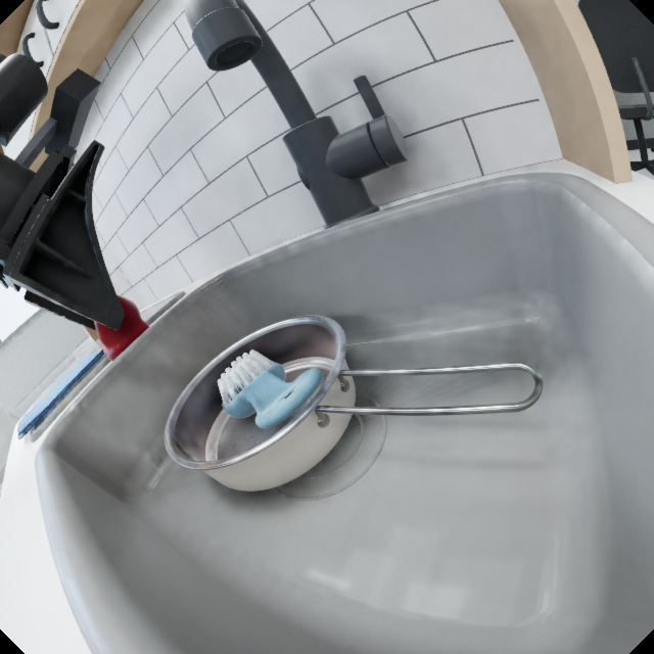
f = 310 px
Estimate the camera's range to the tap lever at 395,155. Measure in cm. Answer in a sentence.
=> It's about 13.7 cm away.
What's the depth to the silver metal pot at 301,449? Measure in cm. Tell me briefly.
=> Somewhere near 10.5 cm.
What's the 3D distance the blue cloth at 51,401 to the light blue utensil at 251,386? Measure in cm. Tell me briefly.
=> ~18.5 cm
